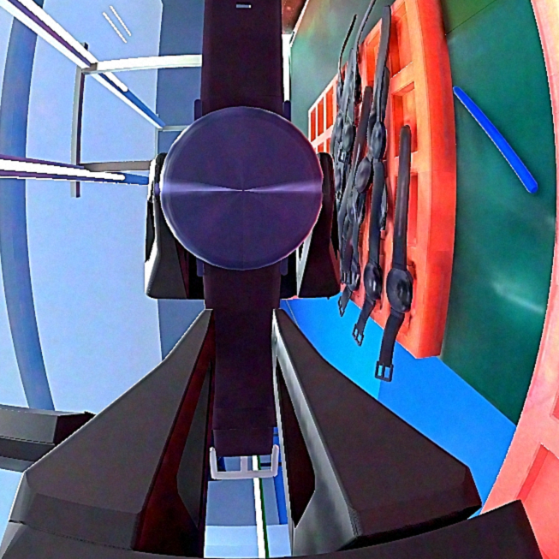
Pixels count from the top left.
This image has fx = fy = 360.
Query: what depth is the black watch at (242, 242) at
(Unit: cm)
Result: 9.7cm, roughly.
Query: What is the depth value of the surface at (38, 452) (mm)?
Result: It's 340mm away.
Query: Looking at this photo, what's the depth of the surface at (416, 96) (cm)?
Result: Looks like 26.4cm.
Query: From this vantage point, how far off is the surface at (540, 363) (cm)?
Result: Its depth is about 14.9cm.
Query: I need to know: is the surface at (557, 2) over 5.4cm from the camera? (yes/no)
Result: Yes.
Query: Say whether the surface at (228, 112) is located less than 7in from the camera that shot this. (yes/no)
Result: Yes.
